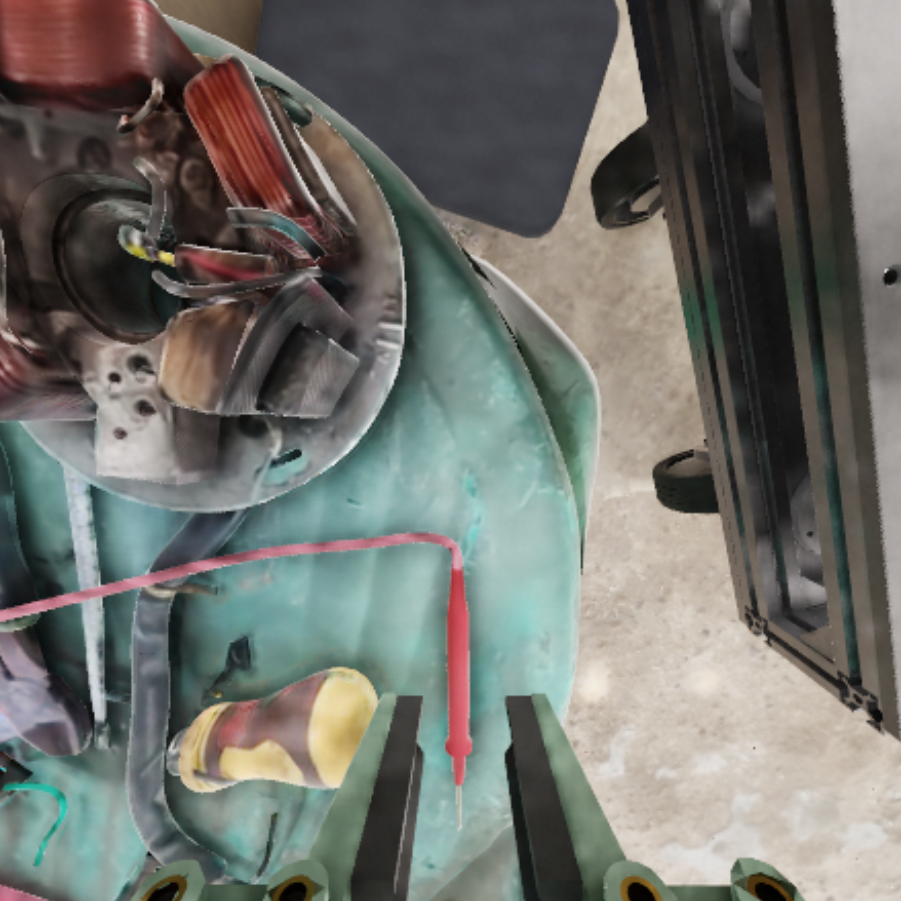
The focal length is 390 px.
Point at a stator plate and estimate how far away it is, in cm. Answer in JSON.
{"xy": [42, 179], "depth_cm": 8.1}
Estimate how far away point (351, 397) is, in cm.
11.0
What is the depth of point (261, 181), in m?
0.076
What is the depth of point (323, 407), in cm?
10.3
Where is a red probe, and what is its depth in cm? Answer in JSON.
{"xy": [456, 655], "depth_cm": 13.5}
